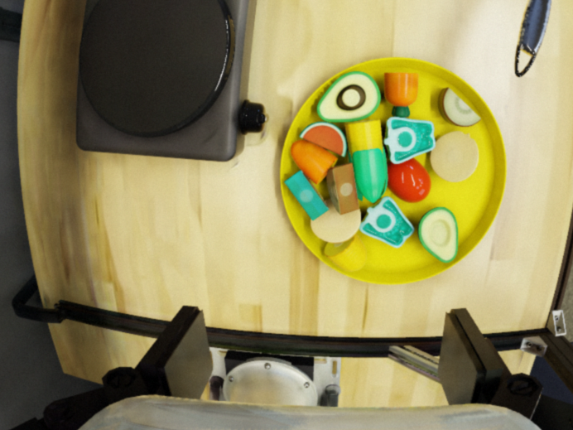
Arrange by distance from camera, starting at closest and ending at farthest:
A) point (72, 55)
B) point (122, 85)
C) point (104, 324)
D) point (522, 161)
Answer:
1. point (122, 85)
2. point (522, 161)
3. point (72, 55)
4. point (104, 324)

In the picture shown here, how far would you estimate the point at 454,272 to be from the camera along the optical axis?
1.407 ft

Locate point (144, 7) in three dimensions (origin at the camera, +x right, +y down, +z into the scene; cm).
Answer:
(-14.4, -19.4, 31.2)

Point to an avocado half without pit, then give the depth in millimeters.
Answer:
(440, 239), 393 millimeters

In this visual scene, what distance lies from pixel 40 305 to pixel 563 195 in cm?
87.6

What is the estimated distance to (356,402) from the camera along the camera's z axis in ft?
1.637

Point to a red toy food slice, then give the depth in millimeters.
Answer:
(323, 138), 376 millimeters

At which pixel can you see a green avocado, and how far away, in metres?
(359, 96), 0.353 metres

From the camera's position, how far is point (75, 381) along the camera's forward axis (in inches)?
28.67

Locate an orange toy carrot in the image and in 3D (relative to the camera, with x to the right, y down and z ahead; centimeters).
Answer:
(404, 89), at (11.3, -12.2, 34.1)

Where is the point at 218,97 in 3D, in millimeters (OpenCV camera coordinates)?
(-66, -109, 342)

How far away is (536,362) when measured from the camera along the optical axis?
1233 mm

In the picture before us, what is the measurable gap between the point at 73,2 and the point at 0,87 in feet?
0.634

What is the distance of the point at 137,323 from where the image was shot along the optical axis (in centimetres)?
47.6

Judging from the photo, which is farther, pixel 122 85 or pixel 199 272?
pixel 199 272

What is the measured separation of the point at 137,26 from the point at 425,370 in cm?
48.9

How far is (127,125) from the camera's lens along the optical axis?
1.134ft

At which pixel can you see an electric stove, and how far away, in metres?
[173,65], 0.325 metres

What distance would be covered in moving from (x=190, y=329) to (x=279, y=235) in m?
0.315

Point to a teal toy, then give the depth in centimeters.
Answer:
[384,215], 39.4 centimeters

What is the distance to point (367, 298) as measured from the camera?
0.449 metres

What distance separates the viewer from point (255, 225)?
43.9 cm

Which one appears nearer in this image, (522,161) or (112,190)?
(522,161)
